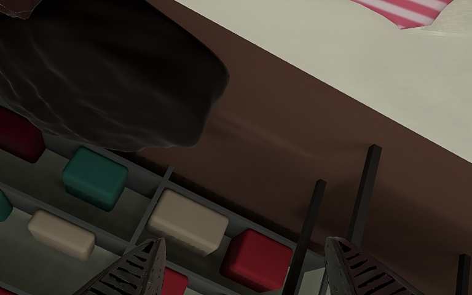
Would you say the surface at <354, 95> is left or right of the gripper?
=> right
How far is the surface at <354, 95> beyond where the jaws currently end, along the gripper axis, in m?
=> 0.264 m
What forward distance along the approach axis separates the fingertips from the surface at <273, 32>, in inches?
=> 10.7 in
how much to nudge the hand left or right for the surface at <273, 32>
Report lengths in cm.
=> 3.1 cm to the right
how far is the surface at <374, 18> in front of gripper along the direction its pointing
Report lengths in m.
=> 0.230 m
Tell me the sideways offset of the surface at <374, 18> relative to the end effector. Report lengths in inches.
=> 4.2 in to the right
